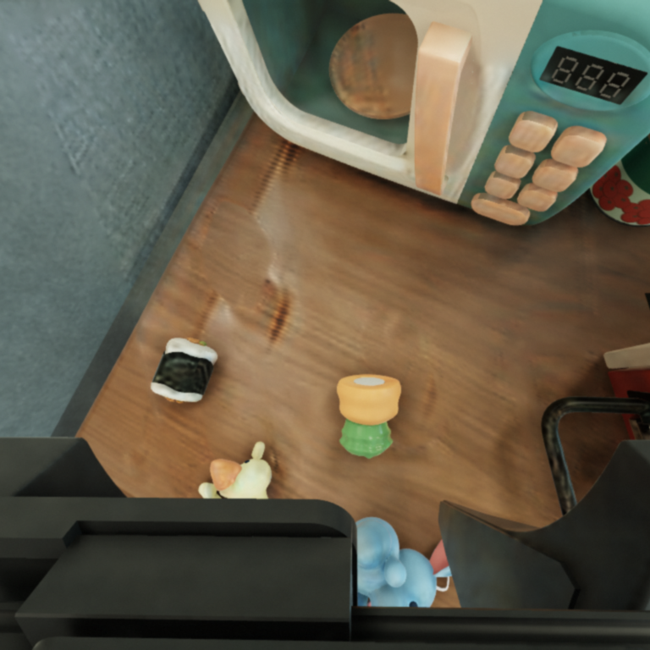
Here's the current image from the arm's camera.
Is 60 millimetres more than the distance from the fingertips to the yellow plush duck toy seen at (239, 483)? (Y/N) N
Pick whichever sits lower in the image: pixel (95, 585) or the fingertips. pixel (95, 585)
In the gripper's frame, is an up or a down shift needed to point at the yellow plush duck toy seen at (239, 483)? down
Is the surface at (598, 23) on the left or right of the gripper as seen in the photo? right
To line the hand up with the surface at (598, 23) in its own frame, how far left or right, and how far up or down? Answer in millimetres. right: 76 millimetres; up: 173 millimetres
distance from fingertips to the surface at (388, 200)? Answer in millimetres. 202 millimetres
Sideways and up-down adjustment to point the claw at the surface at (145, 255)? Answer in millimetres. left: 169 millimetres; up: 72 millimetres
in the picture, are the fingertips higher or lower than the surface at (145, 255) lower
